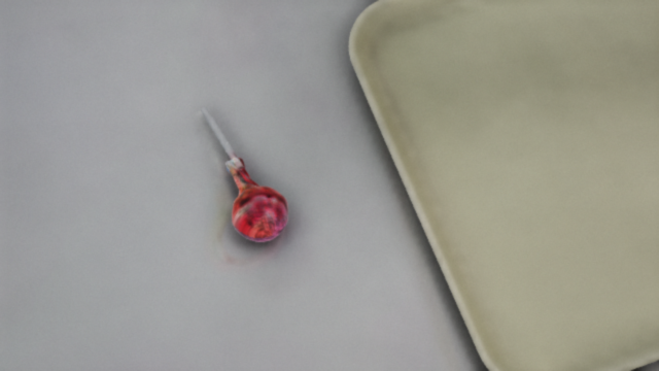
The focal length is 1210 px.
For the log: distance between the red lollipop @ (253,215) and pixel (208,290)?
1.6 in
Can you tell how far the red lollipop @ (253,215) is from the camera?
21.8 in
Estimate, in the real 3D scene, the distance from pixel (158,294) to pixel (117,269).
0.9 in
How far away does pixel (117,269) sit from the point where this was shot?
22.2 in
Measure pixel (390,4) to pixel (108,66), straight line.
5.7 in
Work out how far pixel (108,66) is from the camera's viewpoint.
23.8 in
